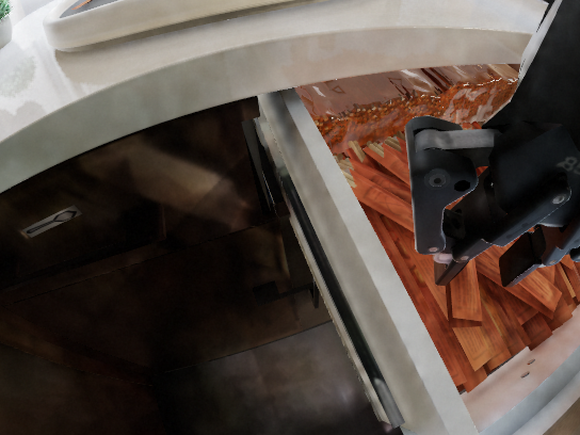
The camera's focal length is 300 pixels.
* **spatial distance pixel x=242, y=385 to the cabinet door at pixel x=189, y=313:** 20 inches
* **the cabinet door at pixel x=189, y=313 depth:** 18 inches
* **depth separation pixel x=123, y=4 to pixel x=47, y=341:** 9 inches
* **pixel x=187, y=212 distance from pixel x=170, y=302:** 8 inches
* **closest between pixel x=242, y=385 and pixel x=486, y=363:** pixel x=486, y=363
